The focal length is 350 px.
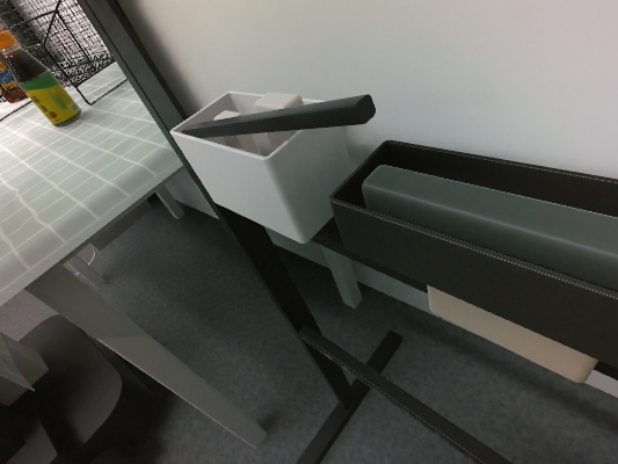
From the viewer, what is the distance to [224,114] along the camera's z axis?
229mm

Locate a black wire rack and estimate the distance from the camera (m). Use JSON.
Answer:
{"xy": [89, 75], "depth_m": 0.701}

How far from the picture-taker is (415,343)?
0.945m

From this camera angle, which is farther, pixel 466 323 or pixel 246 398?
pixel 246 398

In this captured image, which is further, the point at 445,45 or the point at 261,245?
the point at 261,245

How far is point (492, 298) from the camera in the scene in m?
0.132

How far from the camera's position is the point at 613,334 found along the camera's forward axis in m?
0.105

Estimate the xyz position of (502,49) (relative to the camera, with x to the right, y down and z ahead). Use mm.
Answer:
(67, -63, 120)

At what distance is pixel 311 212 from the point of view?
20.4 centimetres

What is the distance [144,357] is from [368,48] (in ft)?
1.892

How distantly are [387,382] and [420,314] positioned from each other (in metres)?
0.544

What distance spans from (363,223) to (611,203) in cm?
9.3

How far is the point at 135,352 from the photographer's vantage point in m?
0.551

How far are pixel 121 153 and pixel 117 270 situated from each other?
1.287 m

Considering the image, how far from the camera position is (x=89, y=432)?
834 millimetres

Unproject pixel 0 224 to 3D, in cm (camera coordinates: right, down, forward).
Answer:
(-37.4, -0.9, 43.2)

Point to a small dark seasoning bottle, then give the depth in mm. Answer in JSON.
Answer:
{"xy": [41, 87], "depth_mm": 606}

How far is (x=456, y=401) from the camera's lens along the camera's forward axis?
0.819 m
